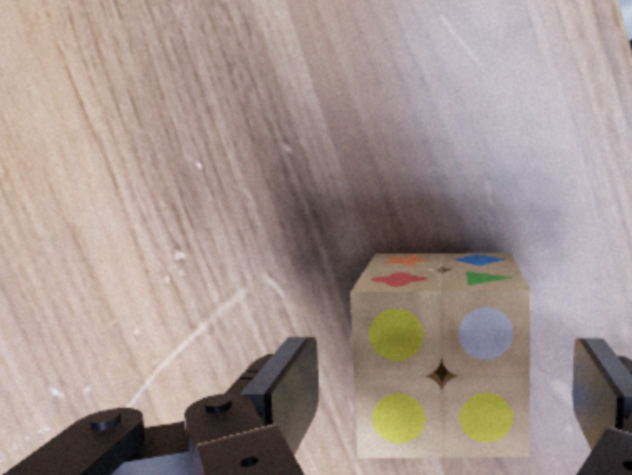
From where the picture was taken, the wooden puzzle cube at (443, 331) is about 146 millimetres away.
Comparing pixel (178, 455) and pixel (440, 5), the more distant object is pixel (440, 5).
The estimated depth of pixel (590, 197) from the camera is 174 millimetres.
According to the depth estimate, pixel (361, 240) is 197 millimetres from the camera.
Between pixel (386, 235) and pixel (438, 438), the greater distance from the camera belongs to pixel (386, 235).
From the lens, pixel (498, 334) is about 142 millimetres away.
